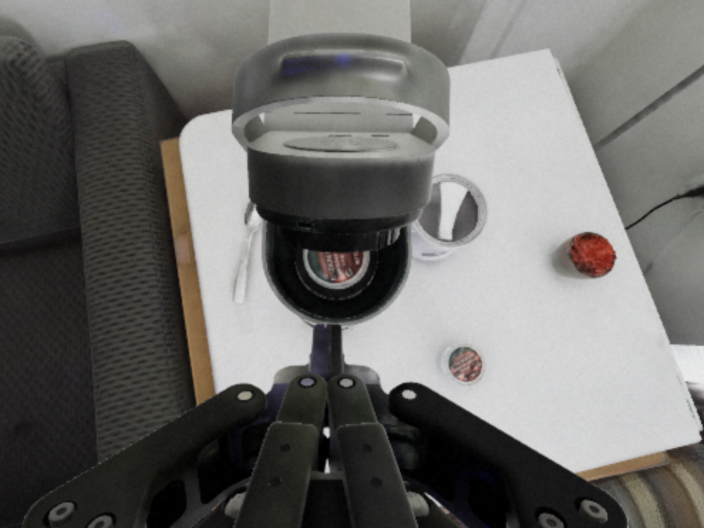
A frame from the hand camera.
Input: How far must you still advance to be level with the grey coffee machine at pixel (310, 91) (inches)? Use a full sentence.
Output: Along where the gripper points, the separation between its tips and the grey coffee machine at pixel (310, 91) is 0.9 in.
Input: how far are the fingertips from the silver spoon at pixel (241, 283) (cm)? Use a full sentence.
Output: From the fingertips, the distance to the silver spoon at pixel (241, 283) comes to 40.1 cm.
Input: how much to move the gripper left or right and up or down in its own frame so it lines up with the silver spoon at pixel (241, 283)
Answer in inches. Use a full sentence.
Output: The alignment correction needed for the silver spoon at pixel (241, 283) in the gripper's frame is 4.7 in left and 4.8 in down.
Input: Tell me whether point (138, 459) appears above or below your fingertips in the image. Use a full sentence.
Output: In the image, point (138, 459) is below the fingertips.
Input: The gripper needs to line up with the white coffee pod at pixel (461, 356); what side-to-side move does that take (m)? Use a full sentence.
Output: The sideways correction needed to align the end effector with the white coffee pod at pixel (461, 356) is 0.165 m right.
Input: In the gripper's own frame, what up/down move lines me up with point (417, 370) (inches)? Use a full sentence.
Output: The up/down move of the end effector in its own frame that lines it up with point (417, 370) is 8.9 in down.
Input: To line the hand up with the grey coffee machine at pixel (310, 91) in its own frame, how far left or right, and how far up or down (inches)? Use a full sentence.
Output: The alignment correction needed for the grey coffee machine at pixel (310, 91) in the gripper frame is 0.3 in left and 4.0 in up.
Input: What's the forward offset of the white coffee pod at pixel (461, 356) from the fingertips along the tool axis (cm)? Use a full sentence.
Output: The approach-axis offset between the TCP and the white coffee pod at pixel (461, 356) is 28.2 cm.
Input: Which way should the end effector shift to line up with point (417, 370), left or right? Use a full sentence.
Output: With respect to the fingers, point (417, 370) is located on the right.
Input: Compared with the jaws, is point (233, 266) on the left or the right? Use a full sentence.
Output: Measured against the claw, point (233, 266) lies left.
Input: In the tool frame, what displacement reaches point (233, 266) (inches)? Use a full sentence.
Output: The fingertips will meet point (233, 266) after a gripper-frame move of 5.2 in left, 4.1 in down and 15.0 in forward.
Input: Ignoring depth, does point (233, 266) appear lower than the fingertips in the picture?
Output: No.
